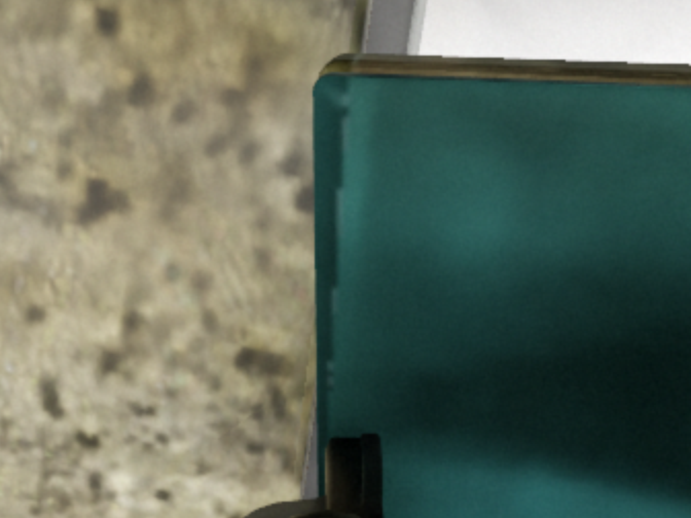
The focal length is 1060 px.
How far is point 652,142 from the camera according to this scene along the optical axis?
13.7 cm

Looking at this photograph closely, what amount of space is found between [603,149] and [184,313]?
0.120m

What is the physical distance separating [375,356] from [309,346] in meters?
0.085

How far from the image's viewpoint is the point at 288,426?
9.35 inches

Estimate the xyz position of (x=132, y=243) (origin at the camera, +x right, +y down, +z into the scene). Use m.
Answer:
(-0.044, -0.003, 0.229)

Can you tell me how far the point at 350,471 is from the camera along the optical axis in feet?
0.464

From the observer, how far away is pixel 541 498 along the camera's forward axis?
15.2 centimetres

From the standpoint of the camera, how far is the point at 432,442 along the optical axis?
0.151 m

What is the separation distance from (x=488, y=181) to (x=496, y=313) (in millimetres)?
18

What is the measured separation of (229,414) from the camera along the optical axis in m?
0.238

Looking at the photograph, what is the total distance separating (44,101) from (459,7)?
0.566ft

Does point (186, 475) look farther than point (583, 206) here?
Yes

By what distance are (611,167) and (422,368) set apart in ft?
0.125

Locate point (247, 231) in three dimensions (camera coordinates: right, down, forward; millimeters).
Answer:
(-20, -6, 225)

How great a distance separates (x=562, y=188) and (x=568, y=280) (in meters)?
0.013

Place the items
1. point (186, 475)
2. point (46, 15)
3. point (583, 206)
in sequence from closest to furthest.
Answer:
point (583, 206), point (46, 15), point (186, 475)

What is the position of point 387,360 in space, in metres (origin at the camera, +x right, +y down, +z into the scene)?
(0.006, 0.014, 0.148)

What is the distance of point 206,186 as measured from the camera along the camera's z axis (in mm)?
223

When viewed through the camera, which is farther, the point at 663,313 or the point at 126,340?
the point at 126,340

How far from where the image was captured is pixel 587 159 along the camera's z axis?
0.452ft

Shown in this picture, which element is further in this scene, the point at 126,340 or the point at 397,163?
the point at 126,340

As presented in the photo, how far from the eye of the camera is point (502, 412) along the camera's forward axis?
0.149m

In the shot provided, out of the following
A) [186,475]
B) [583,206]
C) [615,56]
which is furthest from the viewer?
[615,56]
